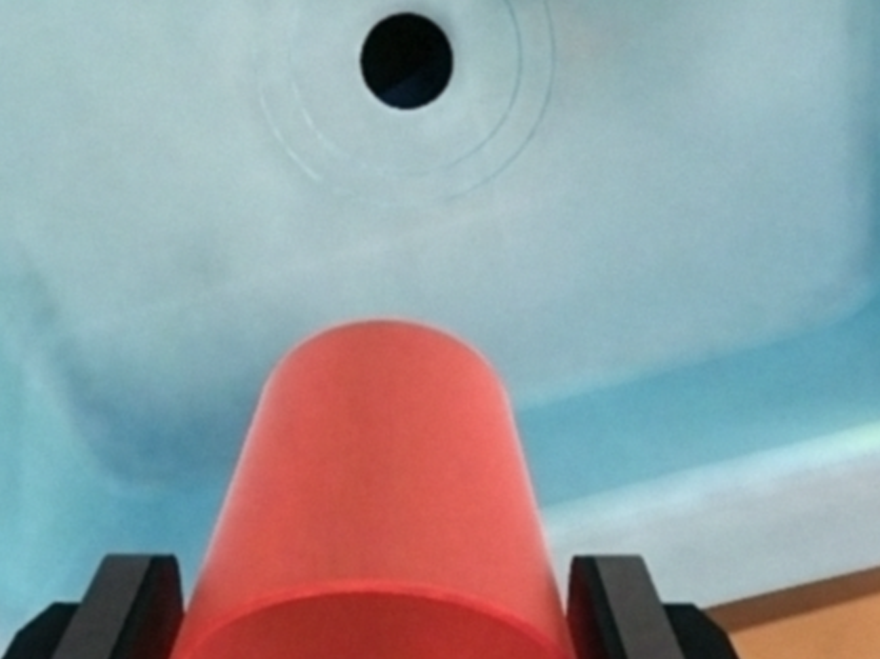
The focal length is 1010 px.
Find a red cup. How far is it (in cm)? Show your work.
Pixel: (350, 506)
Endpoints: (221, 514), (570, 636)
Size in pixels = sqrt((570 - 221)**2 + (636 - 514)**2) = 370 px
True size ~ 3.8 cm
Distance = focal length * true size / size in pixels = 1010 * 3.8 / 370 = 10.4 cm
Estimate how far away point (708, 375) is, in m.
0.219
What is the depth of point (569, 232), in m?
0.214
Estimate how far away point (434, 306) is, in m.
0.221
